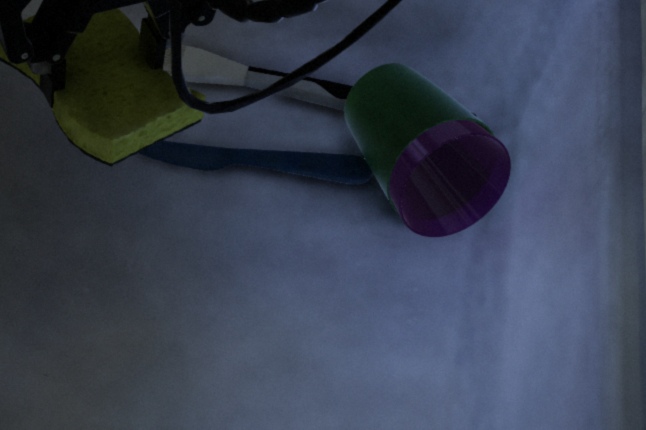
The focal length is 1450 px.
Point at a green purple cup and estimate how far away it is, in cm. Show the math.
Pixel: (447, 154)
Edge pixels: (404, 223), (491, 135)
Size in pixels = sqrt((491 - 404)**2 + (223 - 135)**2) = 124 px
Real size ~ 7.6 cm
Depth = focal length * real size / size in pixels = 1450 * 7.6 / 124 = 88.9 cm
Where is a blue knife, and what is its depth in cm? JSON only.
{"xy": [183, 153], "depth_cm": 92.0}
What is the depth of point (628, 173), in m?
0.727
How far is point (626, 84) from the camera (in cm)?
78.2
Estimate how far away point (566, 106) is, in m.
0.843
